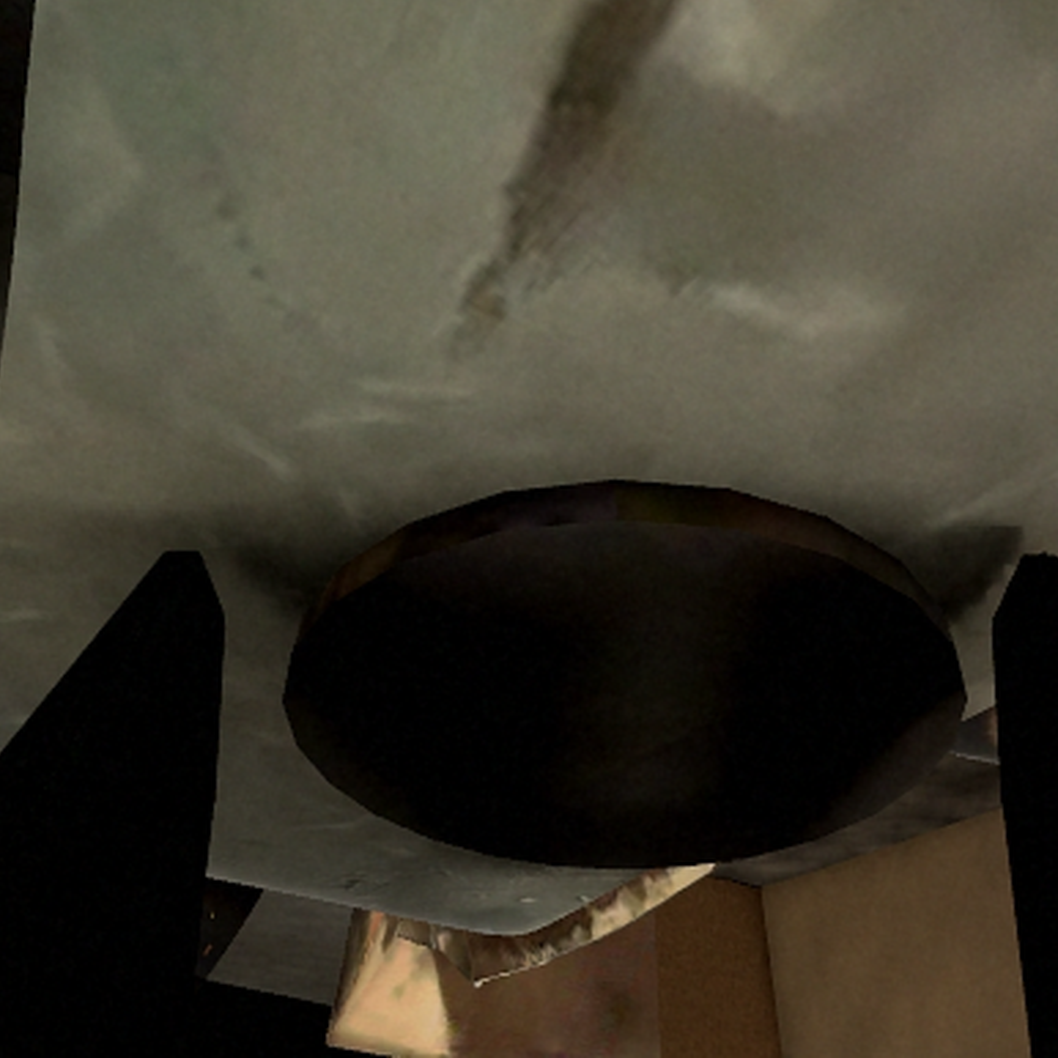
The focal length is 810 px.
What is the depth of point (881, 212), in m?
0.064
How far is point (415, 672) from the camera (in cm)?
9.8
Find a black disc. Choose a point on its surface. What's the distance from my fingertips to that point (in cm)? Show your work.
Where the fingertips would meet: at (610, 635), depth ~ 9.4 cm
Black disc: at (741, 683), depth ~ 9.7 cm
Ahead = object depth - fingertip depth = 9.7 - 9.4 = 0.3 cm
Right of the fingertips ~ 1.6 cm
Down from the fingertips ~ 0.6 cm
Straight-line distance = sqrt(ahead**2 + right**2 + down**2) = sqrt(0.3**2 + 1.6**2 + 0.6**2) = 1.7 cm
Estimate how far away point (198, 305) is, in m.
0.070
